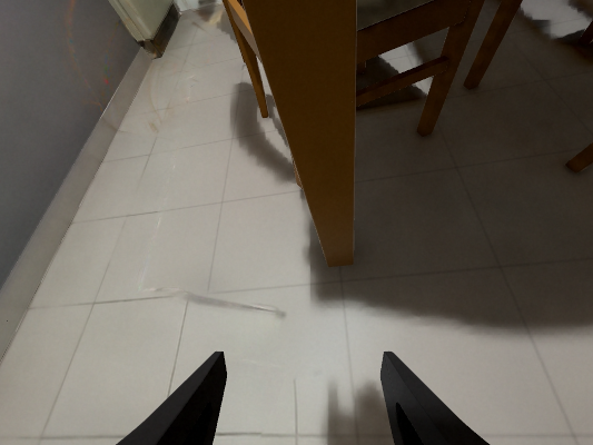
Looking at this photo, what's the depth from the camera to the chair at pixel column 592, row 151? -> Measured from the camera, the chair at pixel column 592, row 151 is 52 centimetres away.
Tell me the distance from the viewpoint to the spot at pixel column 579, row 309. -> The depth of the spot at pixel column 579, row 309 is 45 centimetres.
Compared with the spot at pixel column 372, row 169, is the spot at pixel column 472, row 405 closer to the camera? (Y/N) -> Y.
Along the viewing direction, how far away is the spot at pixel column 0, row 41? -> The z-distance from the camera to the spot at pixel column 0, row 41 is 76 centimetres.
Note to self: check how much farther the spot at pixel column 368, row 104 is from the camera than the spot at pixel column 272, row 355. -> The spot at pixel column 368, row 104 is farther from the camera than the spot at pixel column 272, row 355 by 31 centimetres.
